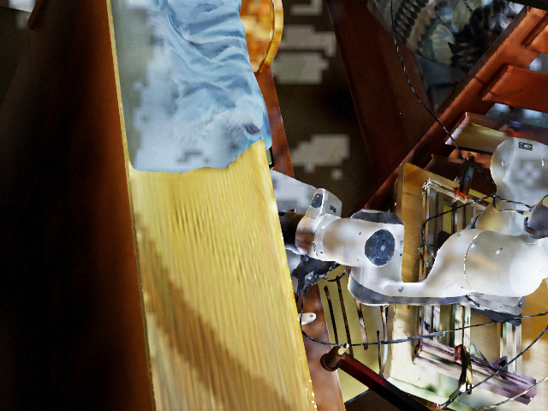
Distance of the surface at 508,205 relative to the blue cloth @ 176,93 in metres?
approximately 0.78 m
Distance of the surface at 54,32 relative to the surface at 396,265 in metres?
approximately 0.81 m
Distance of the surface at 383,187 relative to the surface at 426,104 in metres?
approximately 0.28 m
Distance of the surface at 79,330 relative to the surface at 187,62 in metres?
approximately 0.47 m
For the surface at 508,205 and the surface at 187,62, how much farther from the camera is the first in metres?
approximately 0.37 m
Find the depth of the blue cloth @ 176,93. Give it in metres.
approximately 1.85 m
Under 4 m from the camera, the surface at 79,330? Reply YES or NO.
YES
